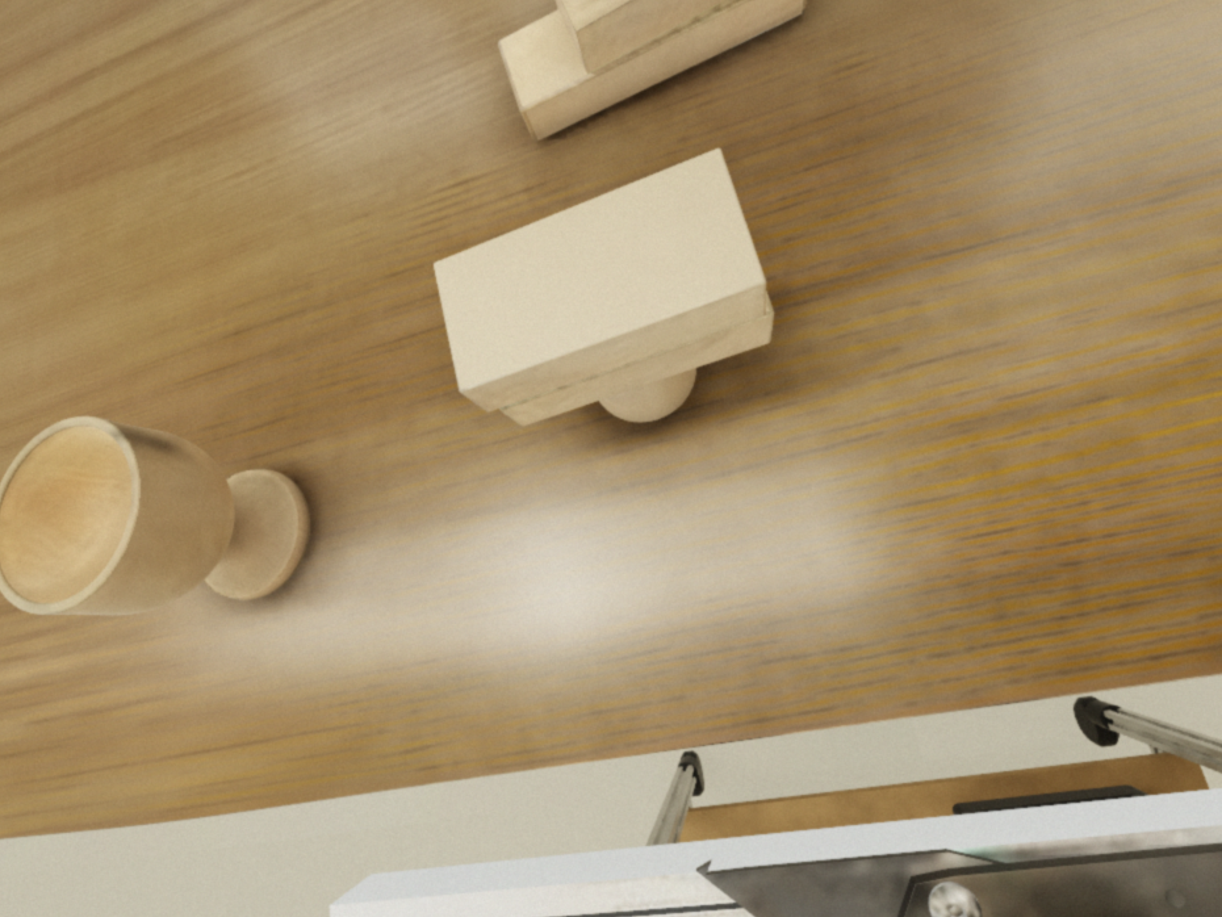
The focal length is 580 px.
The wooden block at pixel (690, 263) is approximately 0.032 m in width.
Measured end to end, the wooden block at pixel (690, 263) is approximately 0.060 m.
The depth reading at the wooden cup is 0.161 m.
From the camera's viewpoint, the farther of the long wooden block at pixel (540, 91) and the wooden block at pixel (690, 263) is the long wooden block.
